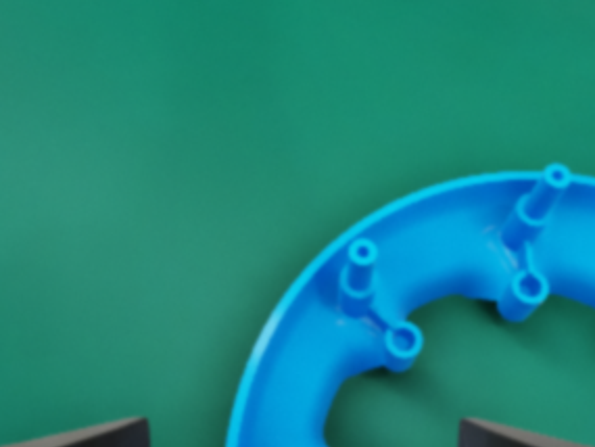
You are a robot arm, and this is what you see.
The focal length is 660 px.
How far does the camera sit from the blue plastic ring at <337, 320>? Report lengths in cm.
Roughly 12.7 cm.
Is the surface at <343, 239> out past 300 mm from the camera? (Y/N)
N
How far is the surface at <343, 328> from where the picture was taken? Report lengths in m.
It's roughly 0.127 m from the lens.
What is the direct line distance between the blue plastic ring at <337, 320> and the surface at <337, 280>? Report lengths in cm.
It's about 0.8 cm.
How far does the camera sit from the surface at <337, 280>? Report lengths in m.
About 0.127 m.
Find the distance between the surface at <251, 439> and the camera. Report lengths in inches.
Somewhere near 4.5 in.
